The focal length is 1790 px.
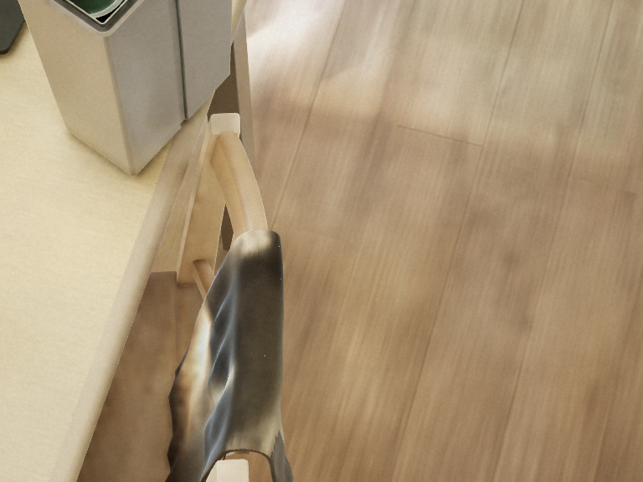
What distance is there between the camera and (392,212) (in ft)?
9.872

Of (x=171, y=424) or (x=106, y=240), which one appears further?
(x=171, y=424)

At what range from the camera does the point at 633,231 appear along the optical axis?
299.2cm

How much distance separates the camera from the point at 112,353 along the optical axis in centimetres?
206.1

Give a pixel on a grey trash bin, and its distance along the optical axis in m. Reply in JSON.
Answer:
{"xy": [115, 79], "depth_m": 1.935}

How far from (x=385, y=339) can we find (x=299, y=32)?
606mm

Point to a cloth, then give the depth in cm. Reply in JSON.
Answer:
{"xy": [212, 415], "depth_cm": 205.4}

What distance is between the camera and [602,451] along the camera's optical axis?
282.3 cm

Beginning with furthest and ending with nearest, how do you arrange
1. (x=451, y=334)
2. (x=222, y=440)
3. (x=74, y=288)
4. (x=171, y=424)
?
(x=451, y=334), (x=171, y=424), (x=74, y=288), (x=222, y=440)

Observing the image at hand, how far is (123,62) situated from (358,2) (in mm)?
1321

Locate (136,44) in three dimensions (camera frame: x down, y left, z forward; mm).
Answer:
(-211, 199, 1922)

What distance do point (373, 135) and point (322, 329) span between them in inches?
14.60

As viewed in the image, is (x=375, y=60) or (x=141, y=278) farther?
(x=375, y=60)

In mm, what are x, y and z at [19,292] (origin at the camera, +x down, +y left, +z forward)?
(60, 352, 2091)

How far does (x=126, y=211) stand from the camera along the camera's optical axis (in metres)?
2.138

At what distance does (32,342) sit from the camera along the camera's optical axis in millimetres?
2064

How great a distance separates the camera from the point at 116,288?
209.4 centimetres

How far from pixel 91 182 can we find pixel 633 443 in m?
1.094

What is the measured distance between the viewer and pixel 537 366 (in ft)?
9.468
